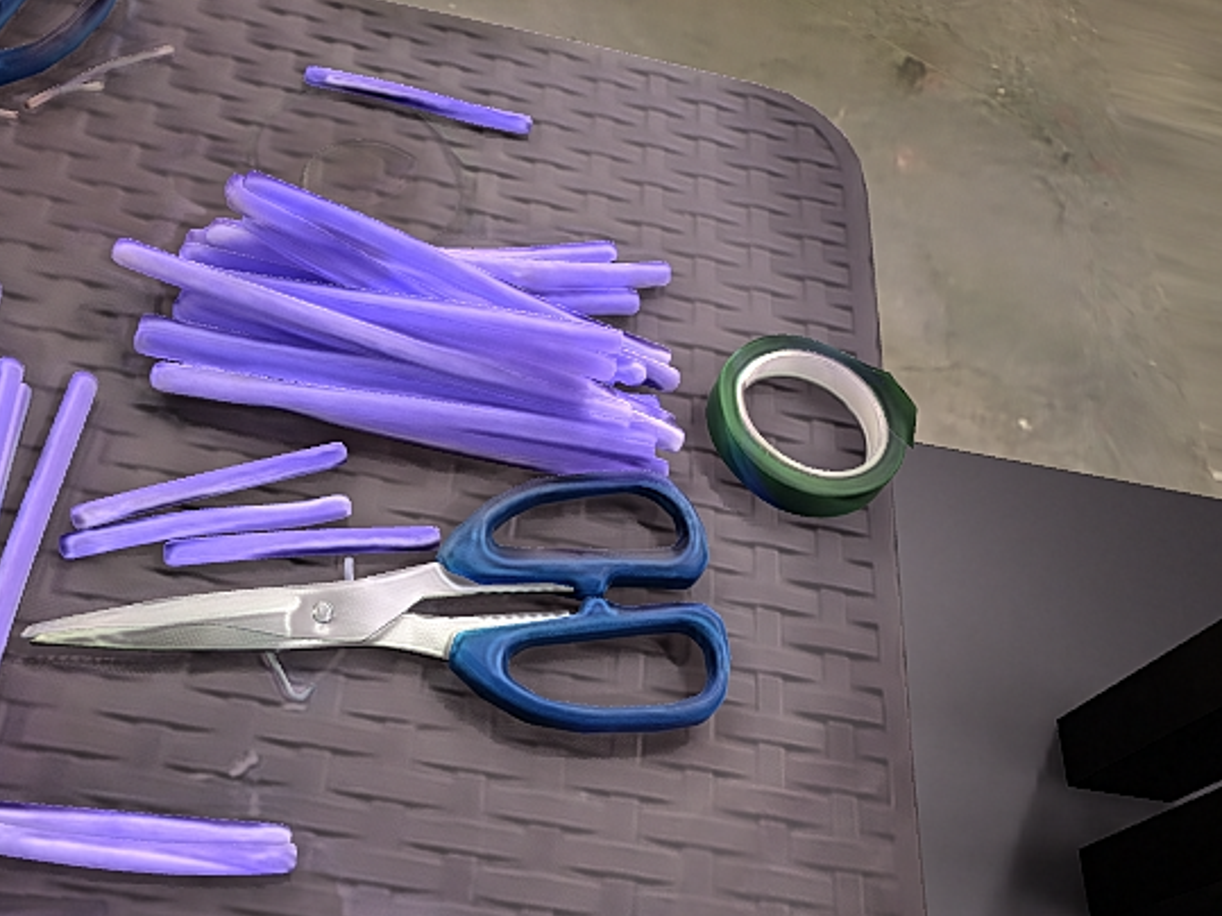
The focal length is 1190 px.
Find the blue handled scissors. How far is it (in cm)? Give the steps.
Position in the image: (597, 617)
Opposite edges: (43, 621), (611, 602)
Size in pixels = √((611 - 43)² + (621 - 602)²) = 568 px
Physical size ≈ 14.5 cm
Depth = focal length × physical size / size in pixels = 1190 × 14.5 / 568 = 30.4 cm
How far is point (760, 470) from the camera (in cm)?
35.1
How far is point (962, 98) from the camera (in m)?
1.667
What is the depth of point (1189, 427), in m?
1.411
